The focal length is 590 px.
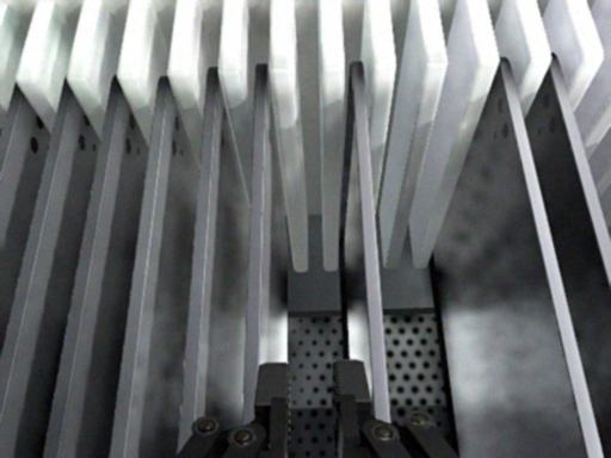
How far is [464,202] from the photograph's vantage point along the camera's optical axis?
35.7 cm

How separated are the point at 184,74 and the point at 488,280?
0.185 metres

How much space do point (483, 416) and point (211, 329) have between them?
17.3 cm

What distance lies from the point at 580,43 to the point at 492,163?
2.71 inches

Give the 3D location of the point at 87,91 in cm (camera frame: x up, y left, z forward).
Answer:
(6.2, 9.8, 26.8)

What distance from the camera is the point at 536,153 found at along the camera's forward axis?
301mm

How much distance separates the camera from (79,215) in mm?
280

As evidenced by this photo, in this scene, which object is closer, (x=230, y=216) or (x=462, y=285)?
(x=230, y=216)

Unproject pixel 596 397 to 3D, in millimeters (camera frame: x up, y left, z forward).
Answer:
(-69, -119, 243)

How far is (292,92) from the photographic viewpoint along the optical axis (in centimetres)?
27.2

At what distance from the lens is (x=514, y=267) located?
27.2cm

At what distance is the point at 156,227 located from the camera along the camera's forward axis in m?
0.247

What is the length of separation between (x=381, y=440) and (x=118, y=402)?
0.108m

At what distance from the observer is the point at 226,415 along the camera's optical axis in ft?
0.899

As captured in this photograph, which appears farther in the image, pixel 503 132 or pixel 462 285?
pixel 462 285

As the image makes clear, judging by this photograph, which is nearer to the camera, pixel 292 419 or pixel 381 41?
pixel 381 41

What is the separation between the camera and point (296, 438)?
0.407m
